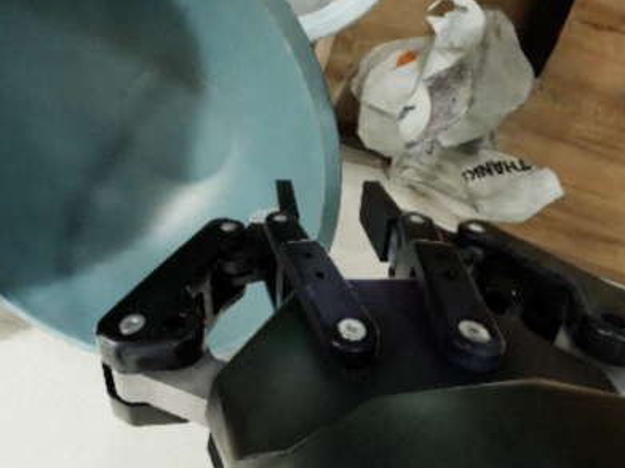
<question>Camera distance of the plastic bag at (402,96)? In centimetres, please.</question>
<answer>around 64 centimeters</answer>
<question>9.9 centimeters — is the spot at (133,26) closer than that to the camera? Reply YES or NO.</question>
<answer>NO</answer>
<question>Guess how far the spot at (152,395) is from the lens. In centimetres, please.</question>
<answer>around 8 centimeters</answer>
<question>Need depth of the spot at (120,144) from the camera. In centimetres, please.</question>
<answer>around 30 centimeters</answer>
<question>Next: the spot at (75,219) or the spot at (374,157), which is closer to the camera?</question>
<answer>the spot at (75,219)</answer>
